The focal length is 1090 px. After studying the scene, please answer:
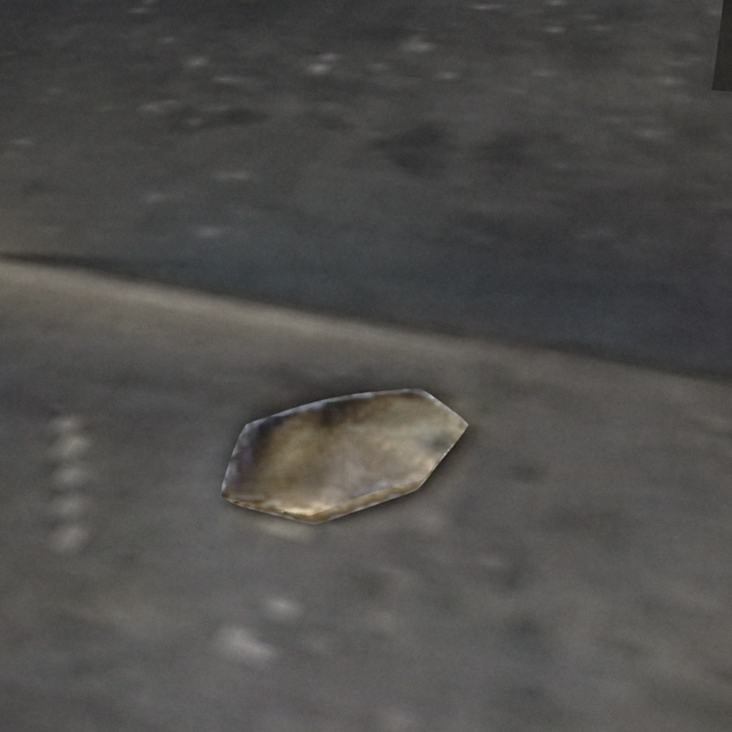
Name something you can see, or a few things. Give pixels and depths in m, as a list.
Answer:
- flat brown chip (330, 469): 0.221 m

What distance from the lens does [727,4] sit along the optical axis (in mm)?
187

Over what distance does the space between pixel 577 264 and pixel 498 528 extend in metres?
0.088

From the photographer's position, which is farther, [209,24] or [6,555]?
[209,24]

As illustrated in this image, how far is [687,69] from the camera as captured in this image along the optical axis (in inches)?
13.56

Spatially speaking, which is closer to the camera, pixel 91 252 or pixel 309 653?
pixel 309 653

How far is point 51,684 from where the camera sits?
198 mm

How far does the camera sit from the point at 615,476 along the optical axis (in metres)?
0.223

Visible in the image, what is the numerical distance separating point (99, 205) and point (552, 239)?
13.0 centimetres

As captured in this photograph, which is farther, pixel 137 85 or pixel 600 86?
pixel 137 85

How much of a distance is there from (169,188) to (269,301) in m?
0.066

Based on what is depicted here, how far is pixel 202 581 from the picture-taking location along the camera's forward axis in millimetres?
212

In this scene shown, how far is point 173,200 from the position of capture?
1.031 feet

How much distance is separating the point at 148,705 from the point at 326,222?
14.8cm

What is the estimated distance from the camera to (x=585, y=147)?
31.6 cm

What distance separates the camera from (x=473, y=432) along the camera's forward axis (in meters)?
0.235

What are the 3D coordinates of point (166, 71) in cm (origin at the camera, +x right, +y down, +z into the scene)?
(-6.9, -10.1, 37.5)

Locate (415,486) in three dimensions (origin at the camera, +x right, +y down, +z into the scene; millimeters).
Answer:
(10, 25, 223)
